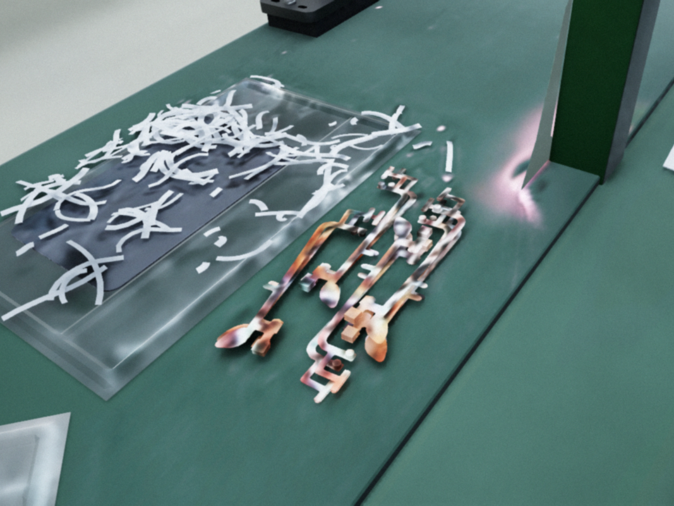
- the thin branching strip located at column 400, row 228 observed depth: 394 millimeters.
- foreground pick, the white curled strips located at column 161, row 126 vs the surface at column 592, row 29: The surface at column 592, row 29.
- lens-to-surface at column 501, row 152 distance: 455 millimeters.
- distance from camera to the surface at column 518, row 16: 629 millimeters.
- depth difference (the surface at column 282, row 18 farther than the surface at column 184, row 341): 295 millimeters.
